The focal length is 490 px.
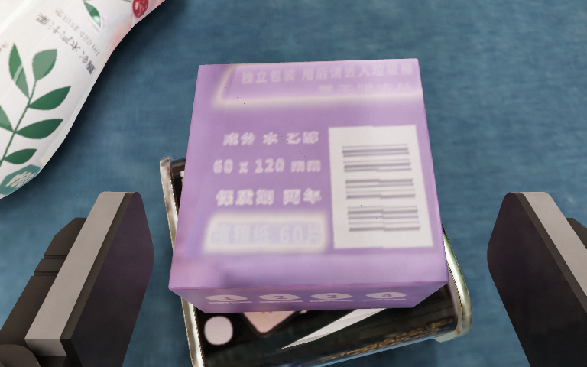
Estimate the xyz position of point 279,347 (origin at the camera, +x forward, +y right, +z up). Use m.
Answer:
(0.160, -0.005, -0.054)

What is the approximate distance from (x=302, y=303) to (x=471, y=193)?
12.4cm

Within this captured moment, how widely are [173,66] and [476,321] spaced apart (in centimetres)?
19.5

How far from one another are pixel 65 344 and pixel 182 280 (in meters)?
0.052

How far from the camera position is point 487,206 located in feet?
0.756

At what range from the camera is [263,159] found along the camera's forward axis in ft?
0.441

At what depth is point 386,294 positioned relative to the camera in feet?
0.440

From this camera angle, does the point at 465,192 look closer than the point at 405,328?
No

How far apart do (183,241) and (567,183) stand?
195mm

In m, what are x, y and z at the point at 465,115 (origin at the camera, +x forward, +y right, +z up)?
(0.250, 0.088, 0.035)

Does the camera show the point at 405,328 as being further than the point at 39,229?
No

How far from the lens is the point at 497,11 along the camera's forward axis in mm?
278

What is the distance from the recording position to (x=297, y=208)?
0.421ft

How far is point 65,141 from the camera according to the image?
24.2 centimetres

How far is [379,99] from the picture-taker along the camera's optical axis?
5.52 inches

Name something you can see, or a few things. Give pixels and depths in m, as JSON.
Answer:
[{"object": "purple box", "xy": [316, 183], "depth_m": 0.131}]

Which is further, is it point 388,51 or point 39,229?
point 388,51

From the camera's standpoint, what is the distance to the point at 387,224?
0.126m
